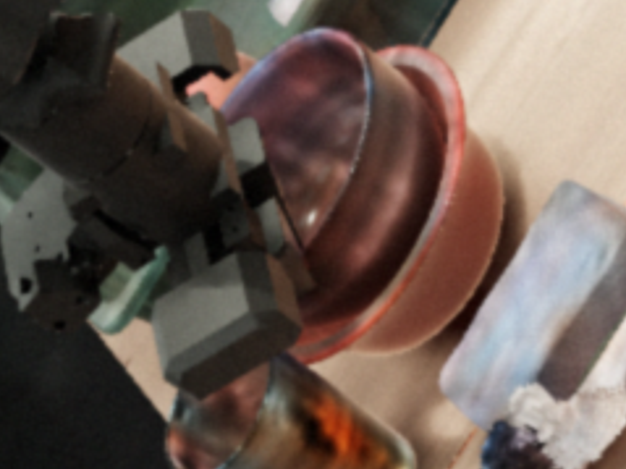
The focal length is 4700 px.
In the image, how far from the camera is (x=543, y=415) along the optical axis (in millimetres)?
2038

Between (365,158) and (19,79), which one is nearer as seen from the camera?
(19,79)

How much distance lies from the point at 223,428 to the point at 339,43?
0.609 feet

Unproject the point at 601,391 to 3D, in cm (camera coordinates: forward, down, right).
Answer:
(202.6, 6.8, 12.4)

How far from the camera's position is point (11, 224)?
2.08m

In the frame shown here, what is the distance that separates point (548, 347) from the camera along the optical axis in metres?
2.07

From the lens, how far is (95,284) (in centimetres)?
204.1

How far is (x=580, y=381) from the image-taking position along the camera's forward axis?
2077 millimetres

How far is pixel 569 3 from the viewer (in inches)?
87.52

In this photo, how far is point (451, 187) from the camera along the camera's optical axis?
211.7 cm

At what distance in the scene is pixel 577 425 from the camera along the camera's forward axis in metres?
2.02

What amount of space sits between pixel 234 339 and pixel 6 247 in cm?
13.7

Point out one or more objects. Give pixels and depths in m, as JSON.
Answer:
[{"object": "white brush", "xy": [543, 467], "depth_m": 2.023}, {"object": "dark brown cup", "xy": [260, 457], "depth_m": 2.102}]

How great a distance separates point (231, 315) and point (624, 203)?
0.720 feet

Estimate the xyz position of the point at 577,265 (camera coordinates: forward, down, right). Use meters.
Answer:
(2.079, 0.014, 0.117)

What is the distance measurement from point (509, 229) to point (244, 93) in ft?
0.47
